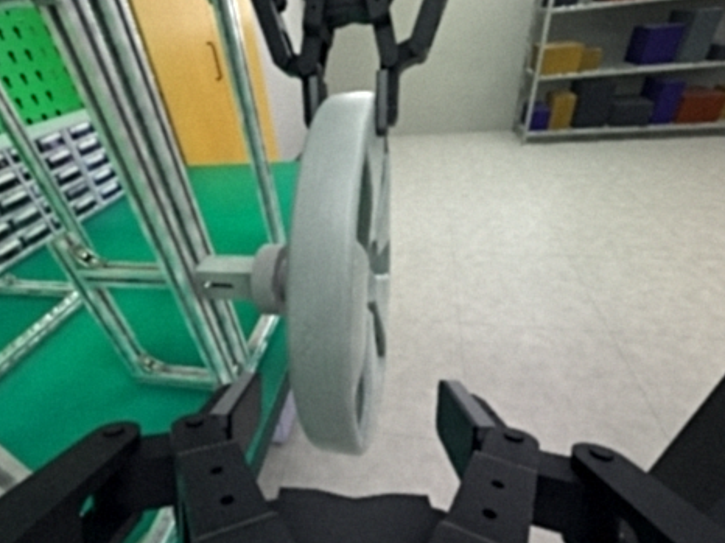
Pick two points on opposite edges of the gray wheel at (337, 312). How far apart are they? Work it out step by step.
Physical size ≈ 22.6 cm
Opposite edges: (337, 95), (337, 454)
Apparent size = 454 - 95 = 359 px
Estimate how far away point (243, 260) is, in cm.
35.2
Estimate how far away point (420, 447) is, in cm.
123.1
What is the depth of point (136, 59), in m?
0.276
